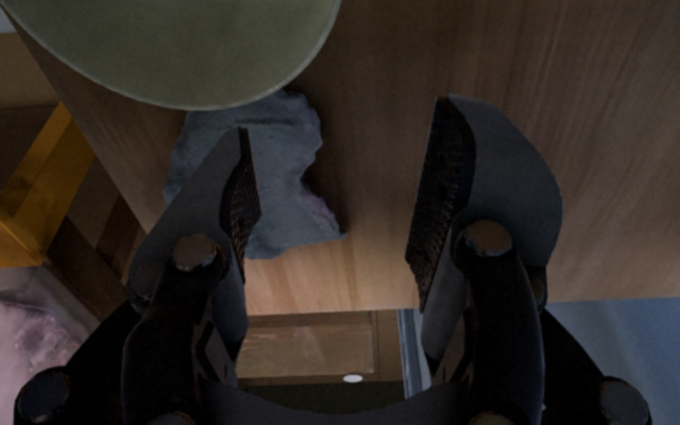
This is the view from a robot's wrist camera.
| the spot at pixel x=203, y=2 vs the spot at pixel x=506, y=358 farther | The spot at pixel x=203, y=2. |
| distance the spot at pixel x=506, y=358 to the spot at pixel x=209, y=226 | 0.063 meters. |
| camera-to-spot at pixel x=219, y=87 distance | 0.184 meters. |
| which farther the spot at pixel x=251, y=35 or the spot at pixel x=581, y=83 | The spot at pixel x=581, y=83. |
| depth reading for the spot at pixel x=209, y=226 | 0.097 meters. |
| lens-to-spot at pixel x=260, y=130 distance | 0.245 meters. |
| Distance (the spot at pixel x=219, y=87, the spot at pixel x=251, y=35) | 0.027 meters. |
